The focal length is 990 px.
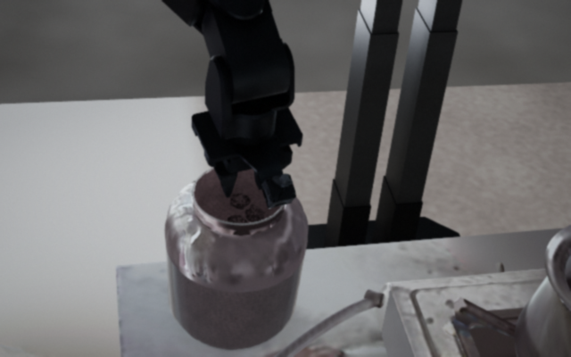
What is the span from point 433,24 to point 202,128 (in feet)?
1.991

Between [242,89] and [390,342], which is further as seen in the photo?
[390,342]

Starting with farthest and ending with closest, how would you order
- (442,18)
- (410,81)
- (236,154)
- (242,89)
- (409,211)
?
1. (409,211)
2. (410,81)
3. (442,18)
4. (236,154)
5. (242,89)

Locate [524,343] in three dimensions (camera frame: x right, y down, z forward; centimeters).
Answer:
(22.0, 15.1, 90.9)

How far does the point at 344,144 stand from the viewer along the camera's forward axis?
1.675 m

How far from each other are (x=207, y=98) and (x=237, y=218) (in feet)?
0.507

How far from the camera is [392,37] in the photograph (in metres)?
1.497

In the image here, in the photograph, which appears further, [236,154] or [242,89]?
[236,154]

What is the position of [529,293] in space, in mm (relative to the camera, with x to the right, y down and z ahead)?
(261, 122, 1055)

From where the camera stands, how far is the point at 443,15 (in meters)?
1.493

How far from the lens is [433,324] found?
1009 millimetres

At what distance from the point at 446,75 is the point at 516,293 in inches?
22.99

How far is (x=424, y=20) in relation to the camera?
1533 mm

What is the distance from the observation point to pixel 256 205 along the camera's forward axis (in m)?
1.117

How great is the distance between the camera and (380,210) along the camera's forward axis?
181.3cm

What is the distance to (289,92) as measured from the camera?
0.966 meters

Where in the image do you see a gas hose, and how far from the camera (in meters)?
[351,311], 1.042 meters

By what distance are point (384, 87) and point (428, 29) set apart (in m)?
0.114
